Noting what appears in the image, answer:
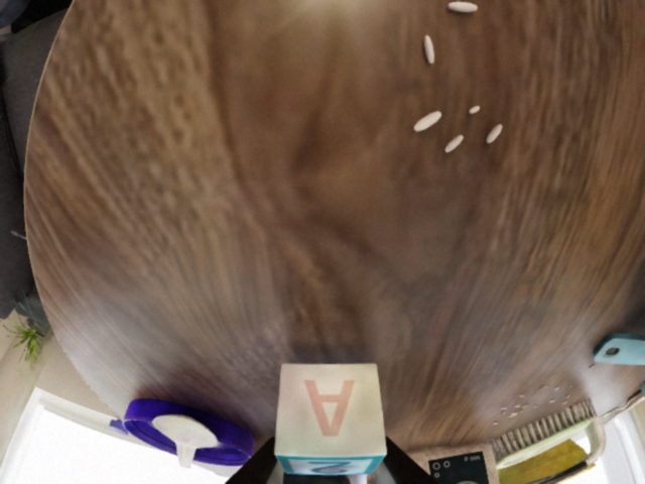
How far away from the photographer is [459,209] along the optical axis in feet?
0.241

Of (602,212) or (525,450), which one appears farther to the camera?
(525,450)

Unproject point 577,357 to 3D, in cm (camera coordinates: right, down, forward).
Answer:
(15.0, 6.8, 12.8)

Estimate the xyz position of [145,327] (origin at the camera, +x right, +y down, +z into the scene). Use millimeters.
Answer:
(-70, 34, 106)

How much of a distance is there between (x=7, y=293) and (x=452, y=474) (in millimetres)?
1277

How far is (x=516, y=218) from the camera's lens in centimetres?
7.4

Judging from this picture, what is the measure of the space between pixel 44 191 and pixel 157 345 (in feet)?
0.252

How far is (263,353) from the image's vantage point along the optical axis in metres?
0.112

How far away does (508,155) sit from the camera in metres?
0.064

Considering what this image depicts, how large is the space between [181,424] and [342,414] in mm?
104

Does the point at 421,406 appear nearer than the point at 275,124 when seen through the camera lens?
No

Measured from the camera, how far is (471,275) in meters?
0.087

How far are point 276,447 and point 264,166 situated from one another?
0.231 feet

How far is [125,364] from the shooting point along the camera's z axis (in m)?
0.127

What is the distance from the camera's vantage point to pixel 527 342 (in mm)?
112

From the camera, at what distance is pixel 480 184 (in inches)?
2.71

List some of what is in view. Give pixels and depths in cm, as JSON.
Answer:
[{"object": "small teal measuring cup", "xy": [630, 348], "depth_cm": 10.9}, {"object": "potted plant", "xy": [43, 329], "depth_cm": 94.2}, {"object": "brush", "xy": [531, 440], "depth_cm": 18.8}, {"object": "toy alphabet block", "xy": [343, 398], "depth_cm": 8.0}]

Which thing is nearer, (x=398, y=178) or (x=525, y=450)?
(x=398, y=178)
